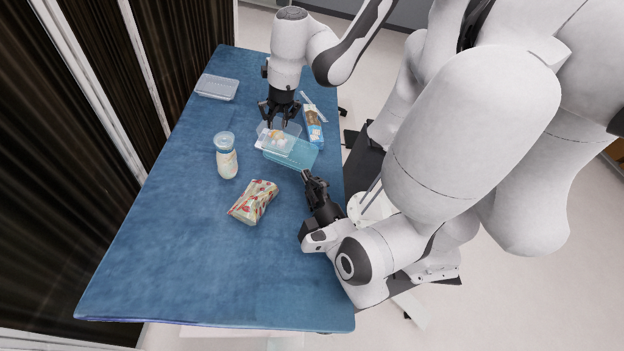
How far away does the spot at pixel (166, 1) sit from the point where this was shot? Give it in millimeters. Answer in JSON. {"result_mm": 945}
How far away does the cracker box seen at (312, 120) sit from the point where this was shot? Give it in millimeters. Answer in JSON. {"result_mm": 929}
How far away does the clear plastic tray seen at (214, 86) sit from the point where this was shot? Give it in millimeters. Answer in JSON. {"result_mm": 951}
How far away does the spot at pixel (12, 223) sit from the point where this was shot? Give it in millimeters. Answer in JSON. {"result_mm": 437}
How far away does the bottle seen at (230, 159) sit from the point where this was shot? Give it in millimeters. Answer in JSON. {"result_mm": 683}
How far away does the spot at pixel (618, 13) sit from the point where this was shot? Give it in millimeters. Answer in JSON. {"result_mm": 157}
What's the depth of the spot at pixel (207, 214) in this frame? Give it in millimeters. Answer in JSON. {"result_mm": 668}
